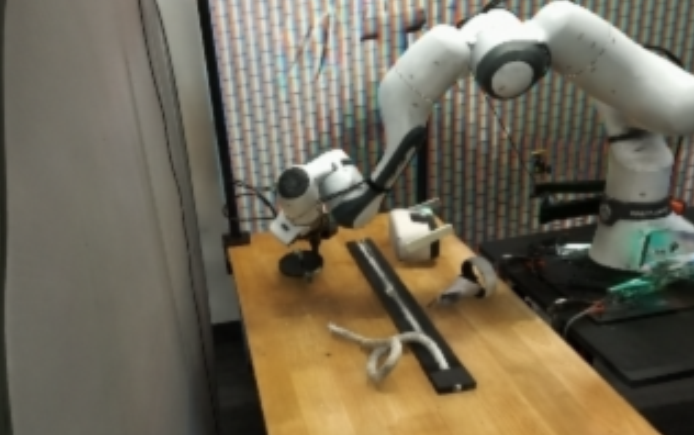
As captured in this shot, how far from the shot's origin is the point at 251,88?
2044mm

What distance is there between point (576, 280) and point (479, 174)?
0.879 metres

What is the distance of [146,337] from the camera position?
1005 millimetres

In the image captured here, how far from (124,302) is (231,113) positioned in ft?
4.089

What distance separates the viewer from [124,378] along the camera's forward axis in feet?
2.652

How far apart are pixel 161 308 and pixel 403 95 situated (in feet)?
1.973

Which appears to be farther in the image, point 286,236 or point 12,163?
point 286,236

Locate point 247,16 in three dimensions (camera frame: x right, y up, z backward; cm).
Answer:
(-30.0, 57.4, -198.0)

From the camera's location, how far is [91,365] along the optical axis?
2.176 feet

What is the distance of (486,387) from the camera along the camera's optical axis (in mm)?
1220

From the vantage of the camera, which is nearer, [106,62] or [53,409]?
[53,409]

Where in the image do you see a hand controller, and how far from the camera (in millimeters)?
[466,286], 1490 millimeters

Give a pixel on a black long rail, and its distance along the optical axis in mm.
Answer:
(383, 271), 1628 mm

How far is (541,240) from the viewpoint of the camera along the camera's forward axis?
1697 millimetres

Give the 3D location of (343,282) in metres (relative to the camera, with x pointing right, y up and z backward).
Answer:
(-0.014, -0.161, -1.622)

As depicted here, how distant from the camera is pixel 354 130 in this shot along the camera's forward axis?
2.175m

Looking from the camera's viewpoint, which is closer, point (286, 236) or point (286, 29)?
point (286, 236)

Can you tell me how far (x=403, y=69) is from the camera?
129.8 centimetres

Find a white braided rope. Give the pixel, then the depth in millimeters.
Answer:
(385, 343), 1271 millimeters

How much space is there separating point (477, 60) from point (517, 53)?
74 mm
